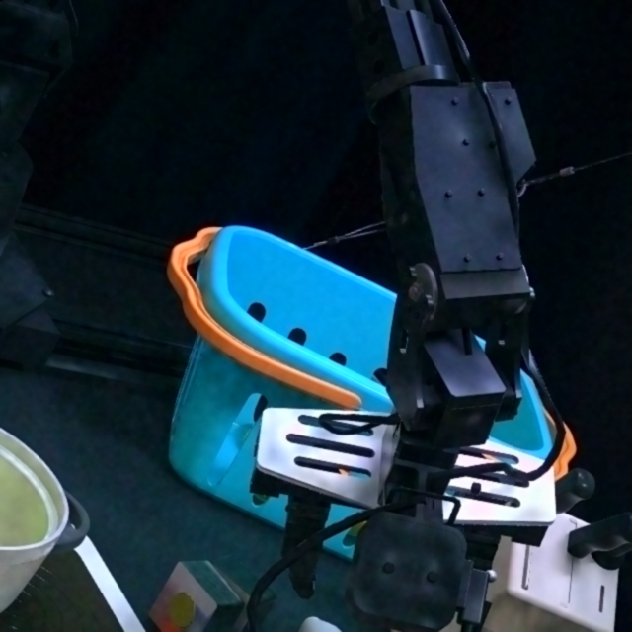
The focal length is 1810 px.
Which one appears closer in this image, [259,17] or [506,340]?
[506,340]

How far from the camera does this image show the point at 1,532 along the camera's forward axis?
87.1 cm

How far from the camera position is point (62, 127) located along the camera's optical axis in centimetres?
134.1

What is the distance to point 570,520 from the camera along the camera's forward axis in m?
1.02

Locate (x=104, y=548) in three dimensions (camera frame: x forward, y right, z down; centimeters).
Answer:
(101.5, -11.9, 13.0)

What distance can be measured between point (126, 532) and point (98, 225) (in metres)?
0.40

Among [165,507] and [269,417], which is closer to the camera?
[269,417]

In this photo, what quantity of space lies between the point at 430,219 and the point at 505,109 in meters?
0.08

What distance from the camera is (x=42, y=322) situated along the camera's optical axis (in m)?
1.14

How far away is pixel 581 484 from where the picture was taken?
0.96 meters

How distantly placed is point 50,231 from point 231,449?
0.867 ft

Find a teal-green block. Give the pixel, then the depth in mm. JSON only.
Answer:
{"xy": [207, 607], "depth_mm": 948}

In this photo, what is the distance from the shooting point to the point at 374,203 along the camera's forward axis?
147.8 centimetres

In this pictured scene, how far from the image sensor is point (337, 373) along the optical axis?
1.06 metres

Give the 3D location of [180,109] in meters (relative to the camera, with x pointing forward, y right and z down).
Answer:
(1.364, -0.102, -0.156)

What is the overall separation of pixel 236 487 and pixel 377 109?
1.130 ft

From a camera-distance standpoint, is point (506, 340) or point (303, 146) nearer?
point (506, 340)

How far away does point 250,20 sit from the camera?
53.10 inches
